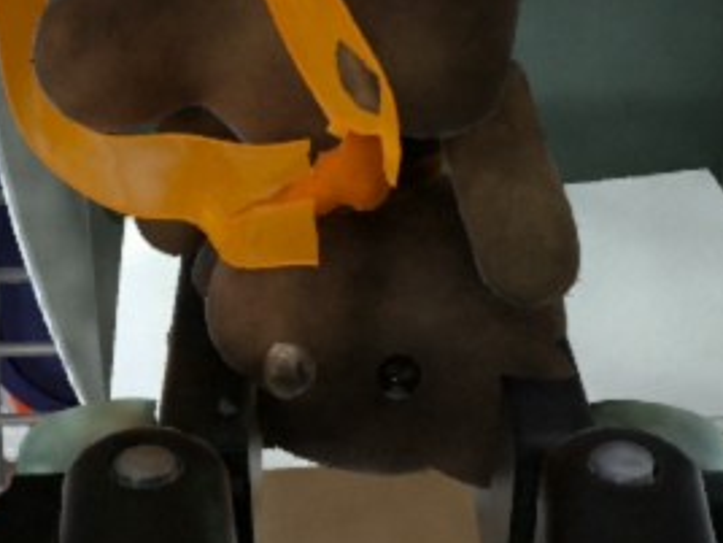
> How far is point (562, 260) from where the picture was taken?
12.9 cm
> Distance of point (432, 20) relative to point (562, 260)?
2.3 cm
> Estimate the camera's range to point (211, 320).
13.6 cm
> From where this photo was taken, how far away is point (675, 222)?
24.1 cm
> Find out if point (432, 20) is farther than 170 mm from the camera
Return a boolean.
false
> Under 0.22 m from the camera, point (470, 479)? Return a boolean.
true
